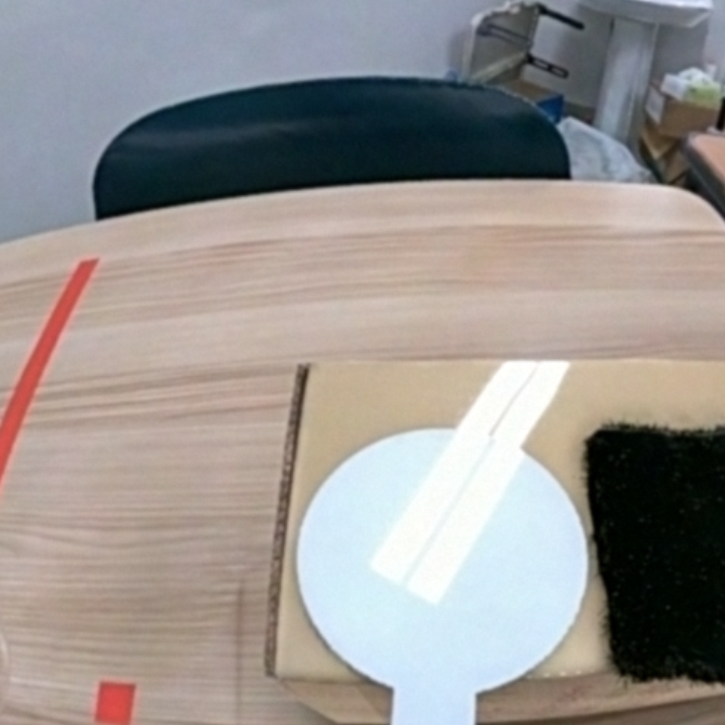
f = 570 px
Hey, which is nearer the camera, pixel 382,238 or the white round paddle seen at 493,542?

the white round paddle seen at 493,542

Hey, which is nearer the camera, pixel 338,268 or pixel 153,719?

pixel 153,719

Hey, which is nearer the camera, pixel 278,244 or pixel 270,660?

pixel 270,660

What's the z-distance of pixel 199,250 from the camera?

41.8cm

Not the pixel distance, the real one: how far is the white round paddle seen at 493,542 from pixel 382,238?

30.6cm

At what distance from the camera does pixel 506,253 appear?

38.1cm

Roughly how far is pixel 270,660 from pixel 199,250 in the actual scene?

35.3cm

